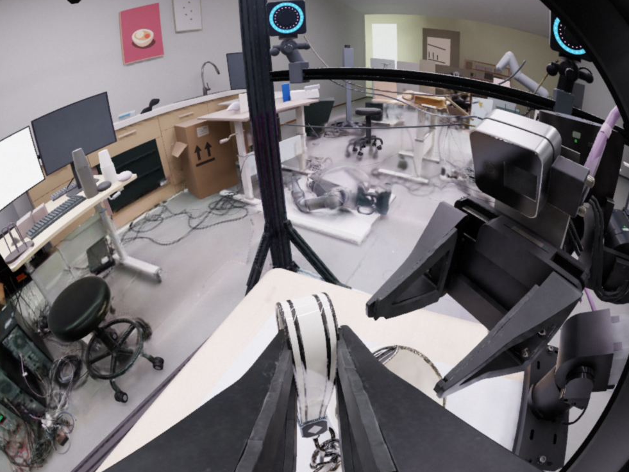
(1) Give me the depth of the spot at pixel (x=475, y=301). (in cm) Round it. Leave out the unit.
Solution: 16
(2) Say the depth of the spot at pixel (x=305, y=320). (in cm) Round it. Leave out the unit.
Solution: 8
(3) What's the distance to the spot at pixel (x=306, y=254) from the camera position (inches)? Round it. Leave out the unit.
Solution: 52
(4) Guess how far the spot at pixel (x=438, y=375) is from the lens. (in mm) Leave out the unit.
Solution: 261
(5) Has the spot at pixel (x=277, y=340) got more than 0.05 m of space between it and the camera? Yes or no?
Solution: Yes
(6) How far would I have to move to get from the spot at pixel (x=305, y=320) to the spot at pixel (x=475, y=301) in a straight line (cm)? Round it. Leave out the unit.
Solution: 14
